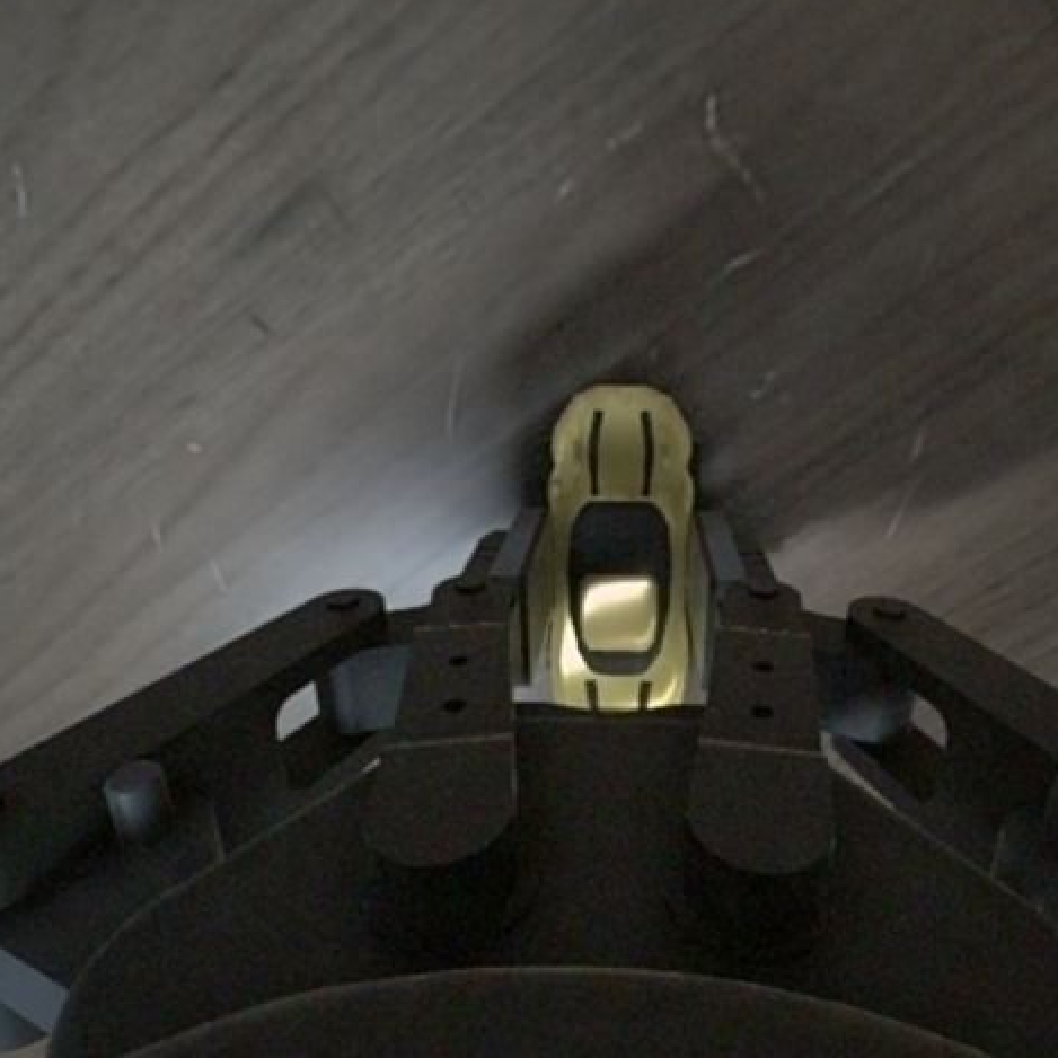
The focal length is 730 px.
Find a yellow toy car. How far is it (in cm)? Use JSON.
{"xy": [614, 592], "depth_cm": 14.3}
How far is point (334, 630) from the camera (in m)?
0.10
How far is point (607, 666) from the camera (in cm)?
15.3
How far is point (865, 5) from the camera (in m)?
0.13
